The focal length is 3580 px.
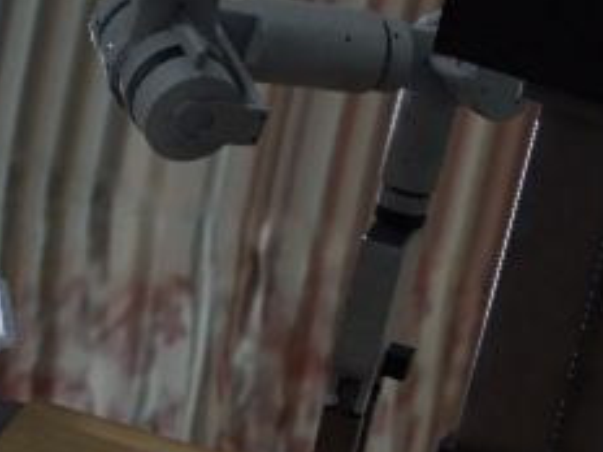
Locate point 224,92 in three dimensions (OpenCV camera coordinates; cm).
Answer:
(-6.1, -10.7, 286.6)

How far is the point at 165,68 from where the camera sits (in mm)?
2860

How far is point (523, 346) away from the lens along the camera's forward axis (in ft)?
8.513

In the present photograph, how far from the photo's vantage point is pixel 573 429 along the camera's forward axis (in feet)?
8.501

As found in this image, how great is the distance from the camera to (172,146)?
288.2 centimetres

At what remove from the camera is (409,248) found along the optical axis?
316.8cm

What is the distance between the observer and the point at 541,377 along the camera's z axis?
259.4cm

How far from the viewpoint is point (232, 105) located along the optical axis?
287.3 cm

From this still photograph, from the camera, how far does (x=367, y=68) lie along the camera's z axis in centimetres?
303.8

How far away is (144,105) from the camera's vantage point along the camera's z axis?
285.9cm
